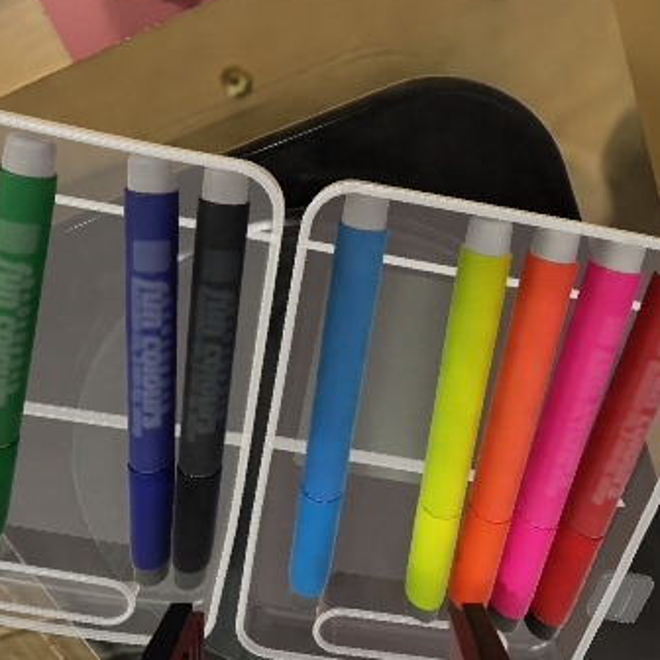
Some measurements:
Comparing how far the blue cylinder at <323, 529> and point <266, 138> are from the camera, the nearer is point <266, 138>.
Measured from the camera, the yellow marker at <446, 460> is 13 centimeters away.
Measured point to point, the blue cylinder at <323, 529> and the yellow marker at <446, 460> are 4 centimeters apart.
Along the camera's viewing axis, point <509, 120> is 12 centimeters out.
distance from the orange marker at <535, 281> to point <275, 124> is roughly 10 centimeters
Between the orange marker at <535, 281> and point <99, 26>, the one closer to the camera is the orange marker at <535, 281>.
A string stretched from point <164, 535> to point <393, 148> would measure 12 centimeters.
